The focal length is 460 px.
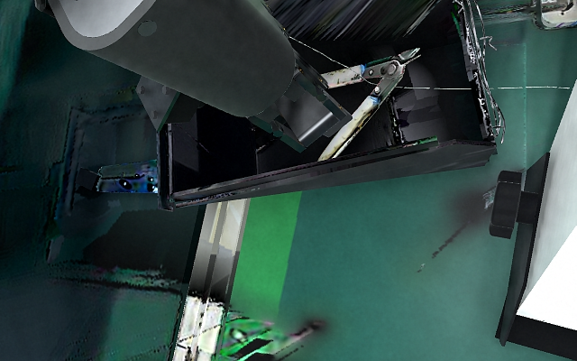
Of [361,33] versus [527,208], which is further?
[361,33]

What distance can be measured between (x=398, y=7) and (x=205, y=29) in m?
0.21

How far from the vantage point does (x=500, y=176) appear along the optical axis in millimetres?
229

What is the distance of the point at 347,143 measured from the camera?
1.173 feet

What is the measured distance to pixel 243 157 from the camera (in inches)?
15.26

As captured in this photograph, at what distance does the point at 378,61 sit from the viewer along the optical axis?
1.106 ft

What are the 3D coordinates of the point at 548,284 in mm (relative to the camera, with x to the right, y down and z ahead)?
(110, 44, 195)

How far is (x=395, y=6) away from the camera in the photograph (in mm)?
309

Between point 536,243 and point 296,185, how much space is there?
134 millimetres

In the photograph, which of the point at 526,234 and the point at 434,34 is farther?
the point at 434,34

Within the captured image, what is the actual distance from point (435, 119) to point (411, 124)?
19 mm

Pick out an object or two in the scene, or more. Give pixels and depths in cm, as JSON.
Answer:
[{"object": "white handled cutter", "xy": [391, 69], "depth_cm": 32.7}]

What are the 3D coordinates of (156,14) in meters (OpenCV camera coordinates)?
(-0.035, -0.043, 0.121)

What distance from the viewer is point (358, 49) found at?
1.172 feet

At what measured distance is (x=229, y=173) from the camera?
36.3cm

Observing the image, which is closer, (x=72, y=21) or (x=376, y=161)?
(x=72, y=21)

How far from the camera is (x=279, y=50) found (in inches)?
6.85

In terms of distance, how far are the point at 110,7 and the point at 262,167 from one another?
28.3 cm
